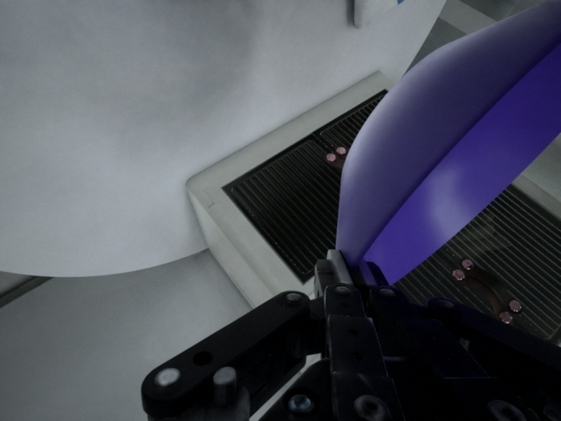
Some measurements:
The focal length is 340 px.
- Looking at this photo, what's the depth of the purple dish at (446, 113) in centimetres? Use a full sentence.
- From where the picture was taken, the purple dish at (446, 113) is about 11.2 centimetres away.
- What distance is the spot at pixel (473, 22) from the camera at in centimetres? Use a full sentence.
- The photo places the spot at pixel (473, 22) at a depth of 89.5 centimetres.
- Please tell me whether the spot at pixel (471, 203) or the spot at pixel (152, 234) is farther from the camera. Use a full sentence.
- Checking the spot at pixel (471, 203) against the spot at pixel (152, 234), the farther from the camera turns out to be the spot at pixel (152, 234).
- Is it the spot at pixel (201, 177) or the spot at pixel (488, 70) that's closer to the camera? Use a full sentence.
- Between the spot at pixel (201, 177) and the spot at pixel (488, 70), the lens is nearest to the spot at pixel (488, 70).
